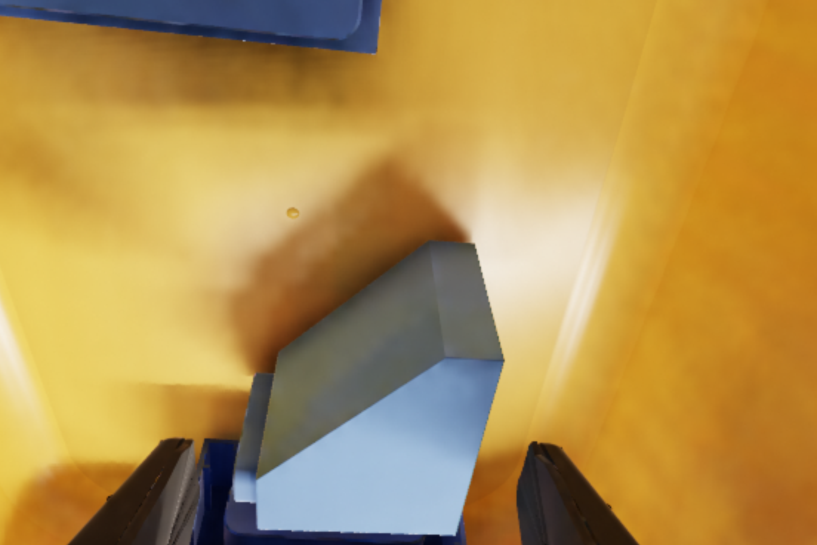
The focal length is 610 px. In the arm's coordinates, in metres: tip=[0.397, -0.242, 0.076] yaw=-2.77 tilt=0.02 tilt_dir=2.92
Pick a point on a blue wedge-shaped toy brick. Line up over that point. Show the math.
Blue wedge-shaped toy brick: pixel (373, 372)
Spot straight below the gripper: (362, 454)
Error right in the image ≈ 0.002 m
Error up in the image ≈ 0.012 m
Image right, in the arm's axes = (cos(yaw), sin(yaw)) = (cos(-2.77), sin(-2.77)) = (-0.932, -0.363)
Image up, in the arm's axes = (-sin(yaw), cos(yaw)) = (0.363, -0.932)
Move = error right × image right + error up × image up = 0.002 × (-0.932, -0.363) + 0.012 × (0.363, -0.932) = (0.002, -0.012) m
Target = tip + move = (0.397, -0.242) + (0.002, -0.012) = (0.399, -0.254) m
Length of the move = √(0.002² + (-0.012)²) = 0.012 m
Lined up before moving (within 0.02 m)? 0.012 < 0.02, so yes
